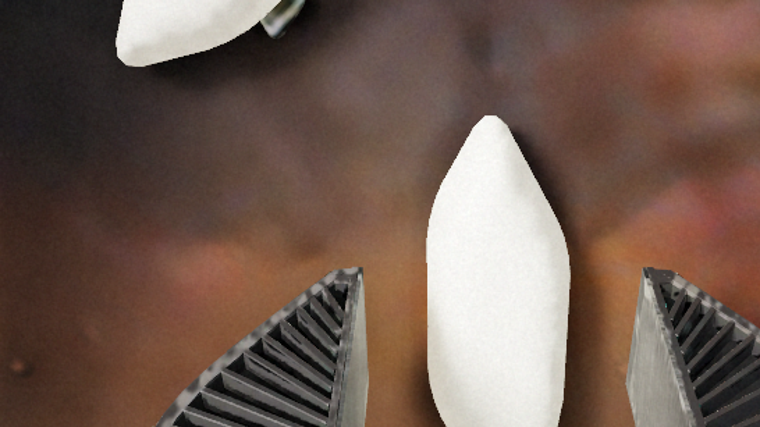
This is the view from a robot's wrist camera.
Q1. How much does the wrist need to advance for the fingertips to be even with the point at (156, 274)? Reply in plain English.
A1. About 14 mm along the axis.

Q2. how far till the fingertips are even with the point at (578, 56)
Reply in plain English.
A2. Estimated 25 mm.

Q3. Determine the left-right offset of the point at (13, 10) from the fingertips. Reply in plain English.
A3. I'd say 82 mm to the left.

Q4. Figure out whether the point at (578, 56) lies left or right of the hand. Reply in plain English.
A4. I'd say right.

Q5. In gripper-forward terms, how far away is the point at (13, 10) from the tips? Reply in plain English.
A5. 27 mm in the pointing direction.

